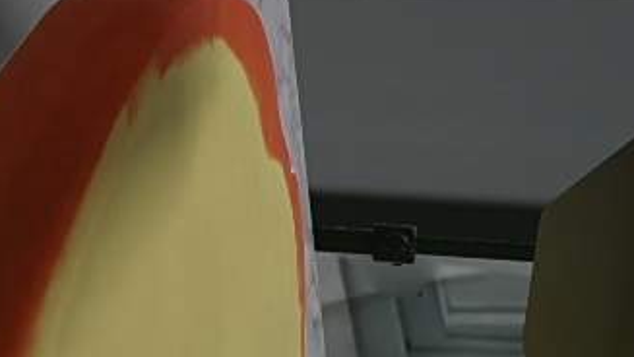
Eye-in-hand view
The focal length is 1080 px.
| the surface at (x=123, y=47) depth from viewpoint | 78 mm |
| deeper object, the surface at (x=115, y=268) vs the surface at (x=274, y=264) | the surface at (x=274, y=264) |
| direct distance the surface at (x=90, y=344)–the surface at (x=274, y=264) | 56 mm |
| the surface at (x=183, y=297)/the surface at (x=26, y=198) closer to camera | the surface at (x=26, y=198) |
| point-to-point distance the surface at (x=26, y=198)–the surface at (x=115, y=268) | 11 mm |
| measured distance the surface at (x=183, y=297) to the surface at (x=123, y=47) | 24 mm |
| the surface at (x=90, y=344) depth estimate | 71 mm |
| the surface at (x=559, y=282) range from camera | 72 mm |
